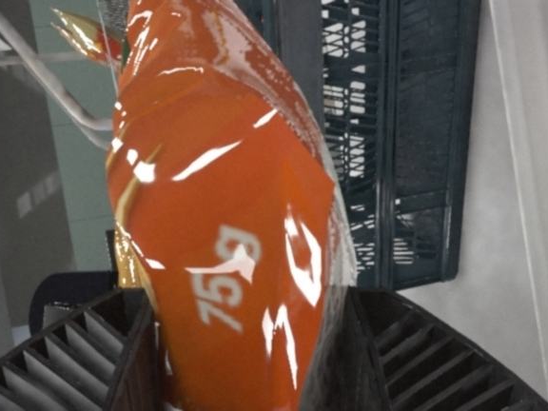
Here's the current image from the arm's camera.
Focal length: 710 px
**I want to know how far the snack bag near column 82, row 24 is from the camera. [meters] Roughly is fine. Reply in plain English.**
The snack bag near column 82, row 24 has a depth from the camera of 1.35 metres.

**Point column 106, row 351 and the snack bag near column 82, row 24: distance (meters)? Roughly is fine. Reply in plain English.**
In the real scene, point column 106, row 351 and the snack bag near column 82, row 24 are separated by 1.34 metres, point to point.

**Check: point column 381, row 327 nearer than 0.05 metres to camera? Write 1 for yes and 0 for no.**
0

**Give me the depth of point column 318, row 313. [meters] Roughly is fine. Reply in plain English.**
The camera sees point column 318, row 313 at a depth of 0.07 metres.

